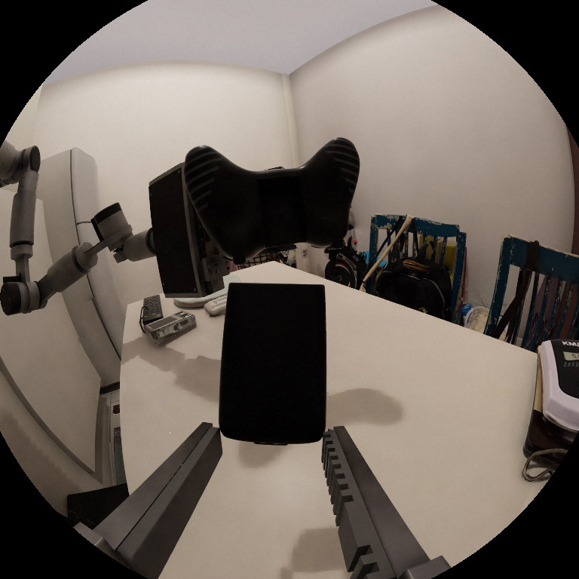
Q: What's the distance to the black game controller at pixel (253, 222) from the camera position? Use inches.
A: approximately 7 inches
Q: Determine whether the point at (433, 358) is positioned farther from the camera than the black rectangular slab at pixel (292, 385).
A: yes
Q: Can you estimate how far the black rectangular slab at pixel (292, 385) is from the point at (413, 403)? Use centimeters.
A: approximately 21 centimeters
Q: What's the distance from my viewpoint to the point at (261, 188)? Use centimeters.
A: approximately 19 centimeters
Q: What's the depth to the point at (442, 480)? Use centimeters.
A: approximately 10 centimeters
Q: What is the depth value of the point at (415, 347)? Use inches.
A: approximately 11 inches
